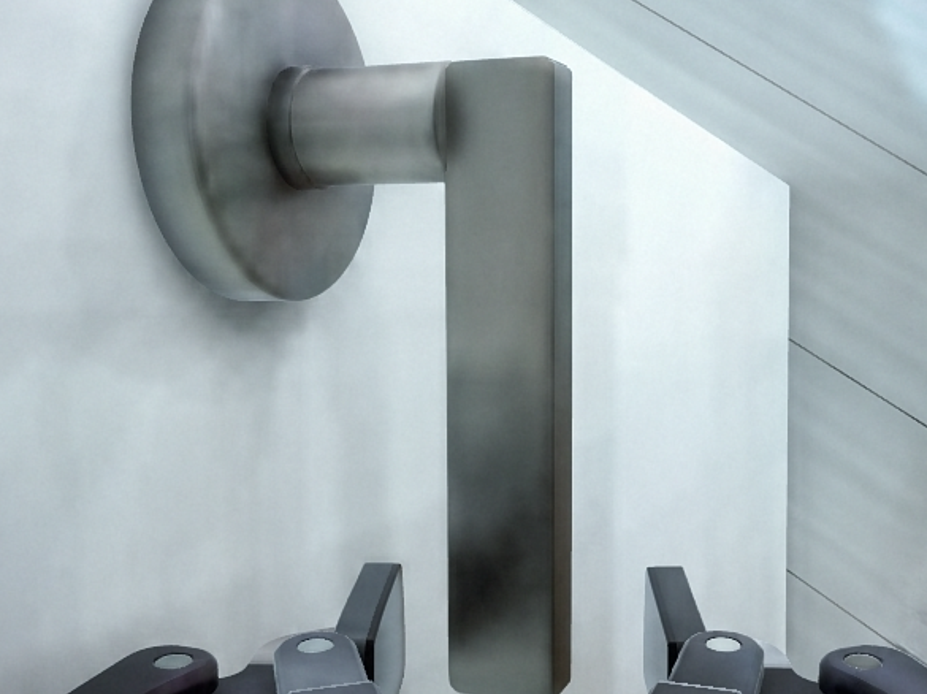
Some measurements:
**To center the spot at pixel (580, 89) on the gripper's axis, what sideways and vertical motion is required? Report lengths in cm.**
The alignment correction needed for the spot at pixel (580, 89) in the gripper frame is 1.9 centimeters right and 11.8 centimeters up.

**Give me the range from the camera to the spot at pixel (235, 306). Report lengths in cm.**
The depth of the spot at pixel (235, 306) is 21.6 centimeters.

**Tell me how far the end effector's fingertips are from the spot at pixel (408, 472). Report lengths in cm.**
The straight-line distance between the gripper tips and the spot at pixel (408, 472) is 9.0 centimeters.

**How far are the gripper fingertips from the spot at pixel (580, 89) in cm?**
From the end effector fingertips to the spot at pixel (580, 89) it is 26.8 centimeters.

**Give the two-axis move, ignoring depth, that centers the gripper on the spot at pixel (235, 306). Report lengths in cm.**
To line the gripper up with the spot at pixel (235, 306), it should move 5.7 centimeters left and 5.6 centimeters up.

